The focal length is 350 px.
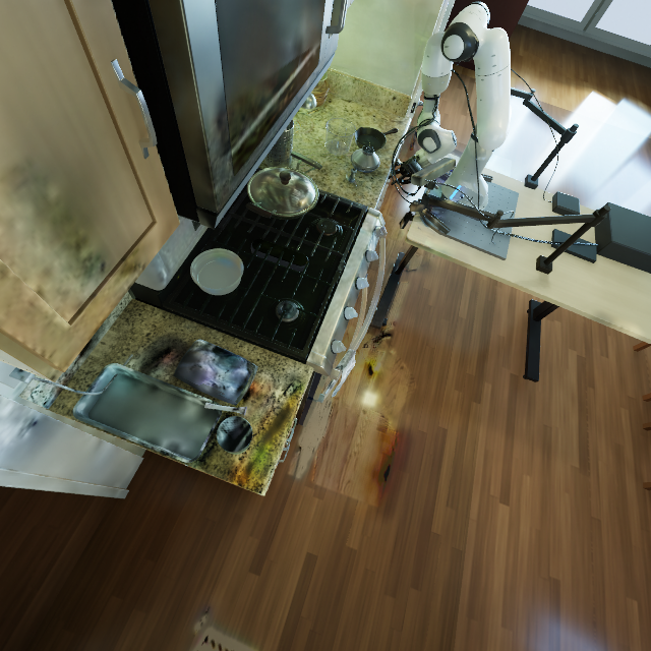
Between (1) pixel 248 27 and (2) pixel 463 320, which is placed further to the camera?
(2) pixel 463 320

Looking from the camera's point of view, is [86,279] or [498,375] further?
[498,375]

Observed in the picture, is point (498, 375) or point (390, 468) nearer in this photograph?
point (390, 468)

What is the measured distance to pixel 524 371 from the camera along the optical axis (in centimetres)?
230.9

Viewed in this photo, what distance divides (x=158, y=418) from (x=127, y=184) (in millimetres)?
694

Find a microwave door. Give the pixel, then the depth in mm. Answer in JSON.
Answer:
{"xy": [237, 52], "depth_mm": 542}

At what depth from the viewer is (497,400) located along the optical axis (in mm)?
2187

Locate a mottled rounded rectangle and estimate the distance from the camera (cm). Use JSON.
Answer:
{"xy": [234, 381], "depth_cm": 106.3}

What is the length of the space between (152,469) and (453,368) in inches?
70.81

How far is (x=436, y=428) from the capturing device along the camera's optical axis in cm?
204.8

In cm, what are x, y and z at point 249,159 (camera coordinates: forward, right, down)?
(73.0, -15.7, -34.4)

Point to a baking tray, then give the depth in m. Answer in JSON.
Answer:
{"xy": [158, 421], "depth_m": 0.999}

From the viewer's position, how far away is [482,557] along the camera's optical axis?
69.64 inches

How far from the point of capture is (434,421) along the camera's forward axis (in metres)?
2.066

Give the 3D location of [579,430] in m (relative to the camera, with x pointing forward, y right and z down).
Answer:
(2.167, 1.558, 0.646)

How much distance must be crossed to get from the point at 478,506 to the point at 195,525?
4.738 feet

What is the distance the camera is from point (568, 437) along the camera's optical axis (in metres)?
2.135

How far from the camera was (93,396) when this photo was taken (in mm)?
983

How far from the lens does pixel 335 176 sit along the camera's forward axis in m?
1.587

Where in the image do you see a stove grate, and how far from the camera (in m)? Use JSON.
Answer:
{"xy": [247, 334], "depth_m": 1.137}

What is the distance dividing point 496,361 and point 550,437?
53.2 centimetres

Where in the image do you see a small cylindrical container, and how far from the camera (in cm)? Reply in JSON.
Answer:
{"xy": [229, 439], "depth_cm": 90.7}
